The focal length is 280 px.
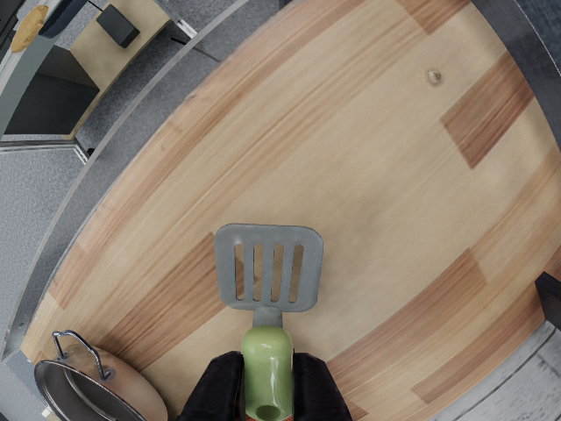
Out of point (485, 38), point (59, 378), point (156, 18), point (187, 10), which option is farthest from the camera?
point (187, 10)

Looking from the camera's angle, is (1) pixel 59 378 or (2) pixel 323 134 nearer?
(2) pixel 323 134

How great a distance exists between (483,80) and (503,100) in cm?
1.6

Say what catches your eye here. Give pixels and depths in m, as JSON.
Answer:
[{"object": "silver metal pot", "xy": [105, 387], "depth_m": 0.108}, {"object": "spatula", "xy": [265, 363], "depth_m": 0.089}]

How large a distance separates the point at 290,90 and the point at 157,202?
7.5cm

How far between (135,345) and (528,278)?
0.778ft

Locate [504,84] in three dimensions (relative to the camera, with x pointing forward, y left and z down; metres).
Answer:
(0.101, -0.113, -0.063)

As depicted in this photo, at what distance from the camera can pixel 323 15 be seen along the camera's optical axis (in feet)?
0.327

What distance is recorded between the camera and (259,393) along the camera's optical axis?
0.297 ft

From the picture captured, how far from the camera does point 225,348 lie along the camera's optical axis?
0.133m

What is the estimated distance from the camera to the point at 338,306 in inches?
4.96

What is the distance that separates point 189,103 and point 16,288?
4.612 ft

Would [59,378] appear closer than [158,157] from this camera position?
No

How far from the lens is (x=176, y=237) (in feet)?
0.397

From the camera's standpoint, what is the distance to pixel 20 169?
72.6 centimetres

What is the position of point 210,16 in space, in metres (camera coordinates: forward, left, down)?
(0.626, 0.189, -0.526)

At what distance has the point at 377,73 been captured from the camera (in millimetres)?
104

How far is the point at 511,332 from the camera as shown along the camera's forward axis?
130mm
